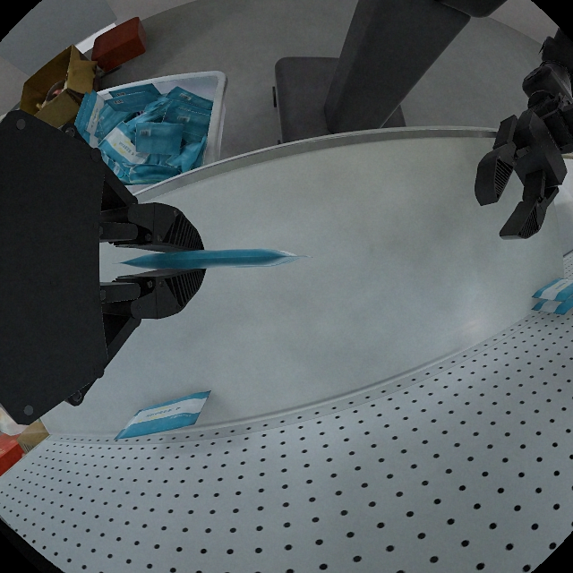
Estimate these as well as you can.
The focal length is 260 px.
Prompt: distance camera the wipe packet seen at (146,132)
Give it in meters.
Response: Maybe 0.454m.

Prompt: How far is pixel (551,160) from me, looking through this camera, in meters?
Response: Close to 0.146m.

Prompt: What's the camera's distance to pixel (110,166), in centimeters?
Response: The camera is 49.5cm from pixel (110,166).

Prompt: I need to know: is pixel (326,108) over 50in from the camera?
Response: nope

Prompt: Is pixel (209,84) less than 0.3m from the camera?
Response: nope

